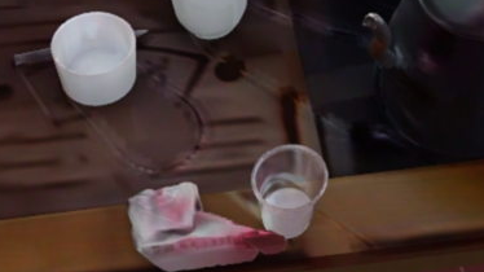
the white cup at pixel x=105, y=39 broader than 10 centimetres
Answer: no
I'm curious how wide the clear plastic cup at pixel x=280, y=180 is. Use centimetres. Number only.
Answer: 5.4
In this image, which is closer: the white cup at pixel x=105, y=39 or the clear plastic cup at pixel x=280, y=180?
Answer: clear plastic cup
